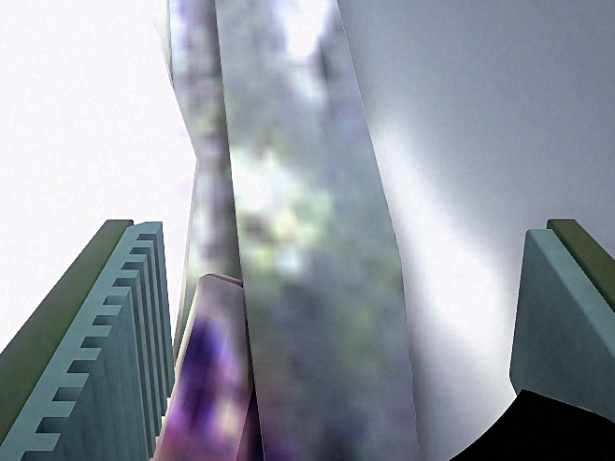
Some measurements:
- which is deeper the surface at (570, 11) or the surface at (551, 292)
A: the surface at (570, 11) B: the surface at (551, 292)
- A
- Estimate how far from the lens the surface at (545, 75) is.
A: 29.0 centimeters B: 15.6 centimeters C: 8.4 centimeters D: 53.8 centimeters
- B
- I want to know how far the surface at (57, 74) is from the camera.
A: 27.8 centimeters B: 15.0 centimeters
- B
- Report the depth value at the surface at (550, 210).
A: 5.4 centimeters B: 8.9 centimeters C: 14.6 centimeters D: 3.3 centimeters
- C
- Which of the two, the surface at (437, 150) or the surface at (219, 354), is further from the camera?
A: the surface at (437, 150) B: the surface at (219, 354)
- A
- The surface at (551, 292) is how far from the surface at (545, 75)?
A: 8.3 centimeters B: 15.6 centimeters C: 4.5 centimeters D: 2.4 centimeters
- A
